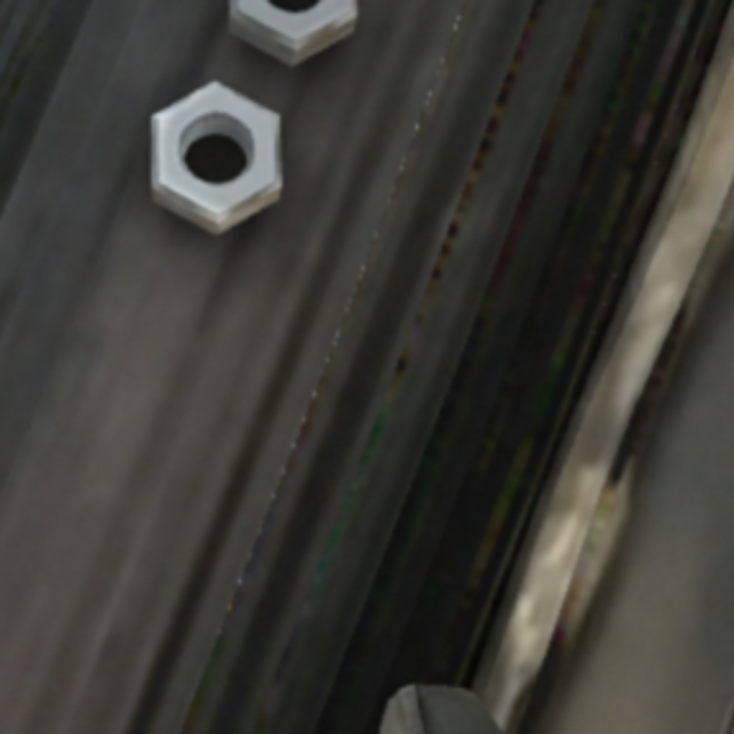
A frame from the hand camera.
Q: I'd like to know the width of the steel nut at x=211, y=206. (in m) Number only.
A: 0.017
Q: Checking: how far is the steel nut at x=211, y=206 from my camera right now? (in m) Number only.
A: 0.217
